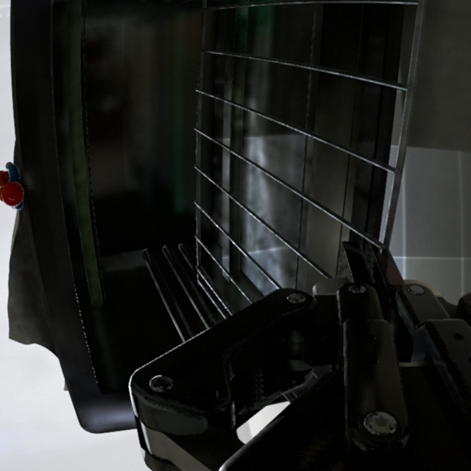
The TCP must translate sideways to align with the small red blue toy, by 15.6 centimetres to the left.
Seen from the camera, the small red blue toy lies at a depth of 17.1 centimetres.
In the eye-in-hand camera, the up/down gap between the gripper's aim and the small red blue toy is 3.4 centimetres up.
